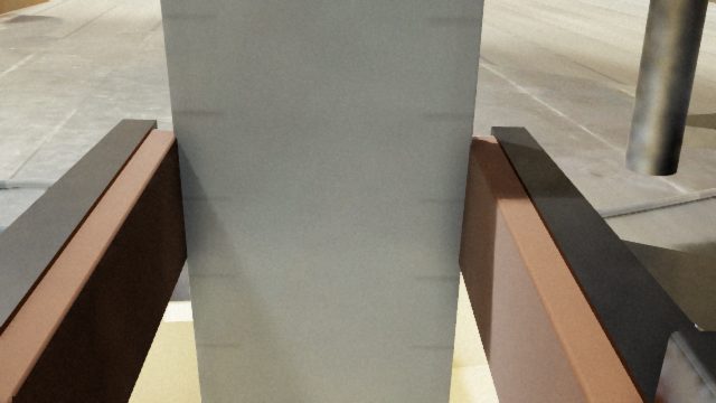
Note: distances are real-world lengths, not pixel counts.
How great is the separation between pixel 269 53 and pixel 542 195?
31 mm

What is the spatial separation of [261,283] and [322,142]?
1.9 cm

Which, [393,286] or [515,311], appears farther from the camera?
[393,286]

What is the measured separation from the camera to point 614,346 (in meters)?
0.04

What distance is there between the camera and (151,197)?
2.68 inches

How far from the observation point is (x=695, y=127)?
35.6cm

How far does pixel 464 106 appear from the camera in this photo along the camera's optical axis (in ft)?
0.25

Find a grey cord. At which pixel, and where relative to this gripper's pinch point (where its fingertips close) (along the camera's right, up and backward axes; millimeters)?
(647, 205), offset (255, -4, -553)

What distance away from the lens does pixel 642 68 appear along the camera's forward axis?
10.93 inches

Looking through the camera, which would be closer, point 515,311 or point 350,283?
point 515,311

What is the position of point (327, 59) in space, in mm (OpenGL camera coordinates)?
(-3, 14, -75)

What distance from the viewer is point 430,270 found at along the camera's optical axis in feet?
0.28

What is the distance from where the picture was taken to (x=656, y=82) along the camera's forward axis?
0.897 feet

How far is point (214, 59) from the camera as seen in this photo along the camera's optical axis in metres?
0.07

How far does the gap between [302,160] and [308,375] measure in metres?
0.03

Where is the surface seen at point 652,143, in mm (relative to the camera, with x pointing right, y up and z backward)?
(113, 22, -280)
